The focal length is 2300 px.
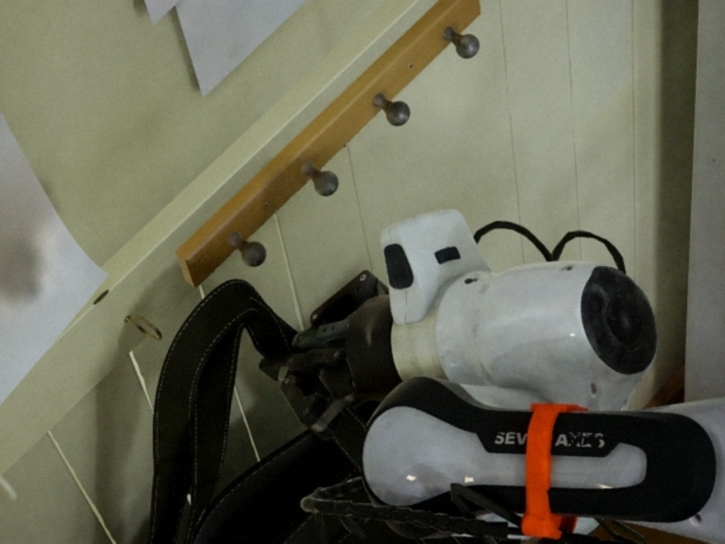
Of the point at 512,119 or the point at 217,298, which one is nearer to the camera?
the point at 217,298

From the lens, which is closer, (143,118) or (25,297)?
(25,297)

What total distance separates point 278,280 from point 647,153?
602 millimetres

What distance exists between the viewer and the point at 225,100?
1.644 m

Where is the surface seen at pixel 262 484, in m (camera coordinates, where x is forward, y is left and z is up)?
(1.929, 0.084, -0.179)

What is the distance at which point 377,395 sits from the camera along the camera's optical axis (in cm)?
159.0

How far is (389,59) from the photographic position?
173.7 cm

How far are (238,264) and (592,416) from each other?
545 millimetres

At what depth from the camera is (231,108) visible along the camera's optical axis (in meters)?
1.657

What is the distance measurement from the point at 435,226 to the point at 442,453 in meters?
0.221

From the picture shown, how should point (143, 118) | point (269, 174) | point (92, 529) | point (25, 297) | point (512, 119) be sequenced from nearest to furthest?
point (25, 297) → point (143, 118) → point (269, 174) → point (92, 529) → point (512, 119)

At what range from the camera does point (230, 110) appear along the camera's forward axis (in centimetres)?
165.8

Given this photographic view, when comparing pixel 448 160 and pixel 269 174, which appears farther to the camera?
pixel 448 160

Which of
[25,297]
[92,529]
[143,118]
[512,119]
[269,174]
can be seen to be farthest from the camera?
[512,119]

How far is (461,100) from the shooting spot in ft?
6.363

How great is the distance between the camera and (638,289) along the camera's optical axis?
57.49 inches

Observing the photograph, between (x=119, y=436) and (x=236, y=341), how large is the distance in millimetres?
251

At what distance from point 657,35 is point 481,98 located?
289 mm

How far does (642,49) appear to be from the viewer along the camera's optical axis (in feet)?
7.134

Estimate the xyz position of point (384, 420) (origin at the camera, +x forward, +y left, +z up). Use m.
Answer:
(1.411, -0.014, -0.091)

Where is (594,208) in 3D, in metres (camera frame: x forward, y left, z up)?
(2.320, -0.234, 0.064)

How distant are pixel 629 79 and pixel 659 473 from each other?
0.960 metres

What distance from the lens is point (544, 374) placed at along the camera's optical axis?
1450mm
